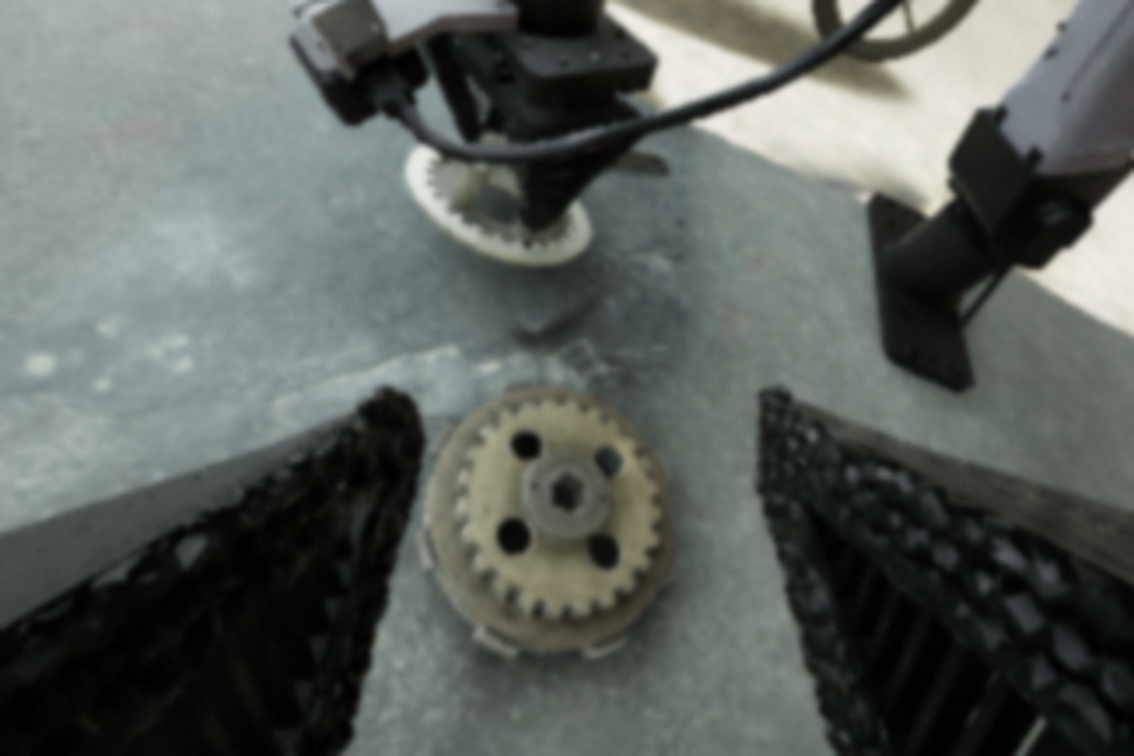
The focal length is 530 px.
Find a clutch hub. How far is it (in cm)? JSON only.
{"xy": [554, 565], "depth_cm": 21.1}
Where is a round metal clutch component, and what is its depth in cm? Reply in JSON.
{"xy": [463, 582], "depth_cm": 20.5}
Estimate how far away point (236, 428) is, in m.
0.225
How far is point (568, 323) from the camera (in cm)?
31.2
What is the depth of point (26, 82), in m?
0.282
